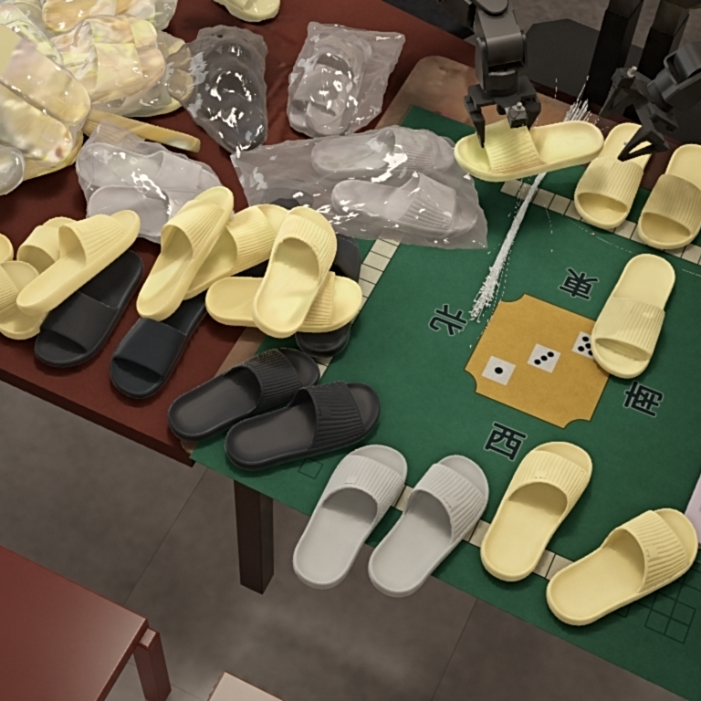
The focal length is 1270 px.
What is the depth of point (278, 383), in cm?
200.8
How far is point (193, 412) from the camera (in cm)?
202.8
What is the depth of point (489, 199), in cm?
230.3
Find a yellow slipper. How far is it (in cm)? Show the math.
Location: (542, 144)
Edges: (457, 160), (598, 129)
Apparent span = √((598 - 457)² + (160 - 129)²) = 144 px
True span ≈ 26.1 cm
Distance from the camera = focal length × true span / apparent span = 1270 × 26.1 / 144 = 230.2 cm
